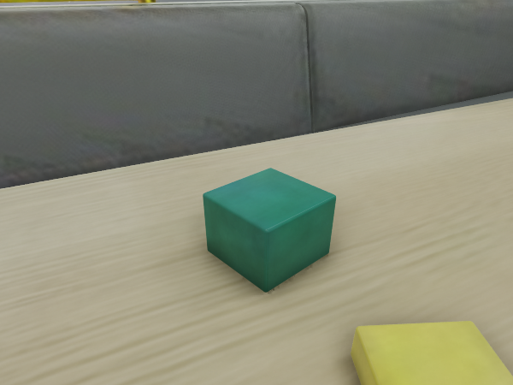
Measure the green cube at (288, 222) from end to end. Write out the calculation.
Real span: about 4.8 cm
Opposite edges: (210, 252), (335, 204)
Span in the image = sqrt((335 - 210)^2 + (252 - 204)^2) = 134 px
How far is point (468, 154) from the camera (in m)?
0.222
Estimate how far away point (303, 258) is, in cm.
12.9
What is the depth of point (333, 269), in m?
0.133
